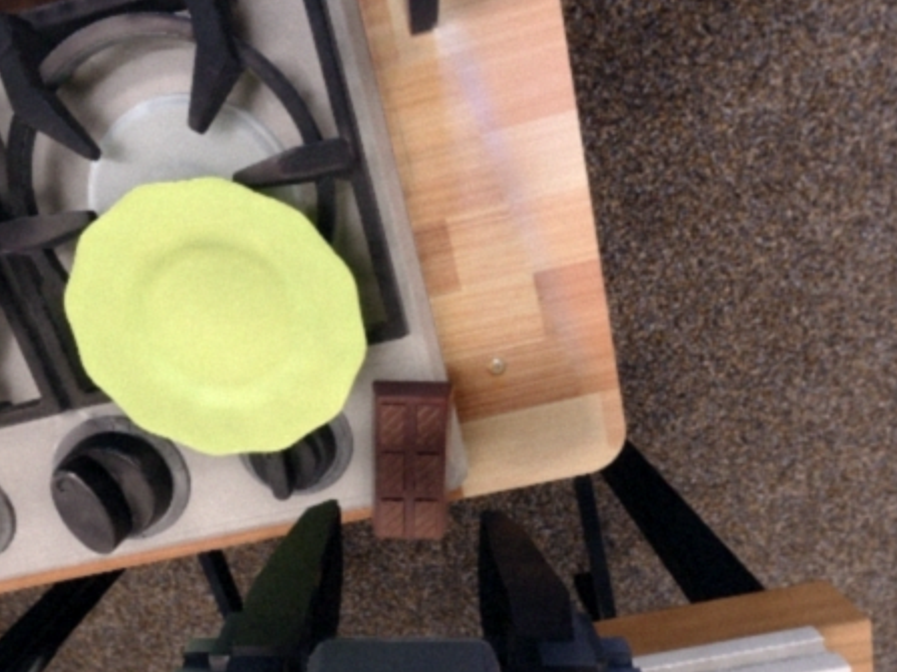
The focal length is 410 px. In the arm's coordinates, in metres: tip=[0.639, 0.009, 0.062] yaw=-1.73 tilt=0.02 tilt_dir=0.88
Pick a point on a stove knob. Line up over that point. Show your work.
Stove knob: at (115, 468)
Going straight down, the gripper lands at: (413, 468)
Error right in the picture ≈ -0.120 m
Error up in the picture ≈ -0.001 m
Picture right, in the arm's axes = (cos(yaw), sin(yaw)) = (cos(-1.73), sin(-1.73)) = (-0.159, -0.987)
Picture up, in the arm's axes = (-sin(yaw), cos(yaw)) = (0.987, -0.159)
Move = error right · picture right + error up · picture up = -0.120 · (-0.159, -0.987) + (-0.001) · (0.987, -0.159) = (0.018, 0.119) m
Goal = tip + move = (0.639, 0.009) + (0.018, 0.119) = (0.657, 0.128) m
Length of the move = √(0.018² + 0.119²) = 0.120 m
Lined up before moving (within 0.02 m)? 0.120 ≥ 0.02, so no
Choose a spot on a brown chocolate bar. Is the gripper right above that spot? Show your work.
Brown chocolate bar: at (404, 416)
Going straight down, the gripper lands at: (413, 468)
Error right in the picture ≈ -0.004 m
Error up in the picture ≈ 0.024 m
Picture right, in the arm's axes = (cos(yaw), sin(yaw)) = (cos(-1.73), sin(-1.73)) = (-0.159, -0.987)
Picture up, in the arm's axes = (-sin(yaw), cos(yaw)) = (0.987, -0.159)
Move = error right · picture right + error up · picture up = -0.004 · (-0.159, -0.987) + 0.024 · (0.987, -0.159) = (0.024, 0.000) m
Goal = tip + move = (0.639, 0.009) + (0.024, 0.000) = (0.663, 0.009) m
Length of the move = √(0.024² + 0.000²) = 0.024 m
Lined up (within 0.02 m)? 0.024 ≥ 0.02, so no
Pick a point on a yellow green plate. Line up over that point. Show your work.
Yellow green plate: at (267, 303)
Going straight down, the gripper lands at: (413, 468)
Error right in the picture ≈ -0.049 m
Error up in the picture ≈ 0.069 m
Picture right, in the arm's axes = (cos(yaw), sin(yaw)) = (cos(-1.73), sin(-1.73)) = (-0.159, -0.987)
Picture up, in the arm's axes = (-sin(yaw), cos(yaw)) = (0.987, -0.159)
Move = error right · picture right + error up · picture up = -0.049 · (-0.159, -0.987) + 0.069 · (0.987, -0.159) = (0.076, 0.037) m
Goal = tip + move = (0.639, 0.009) + (0.076, 0.037) = (0.715, 0.046) m
Length of the move = √(0.076² + 0.037²) = 0.085 m
Lined up before moving (within 0.02 m)? 0.085 ≥ 0.02, so no
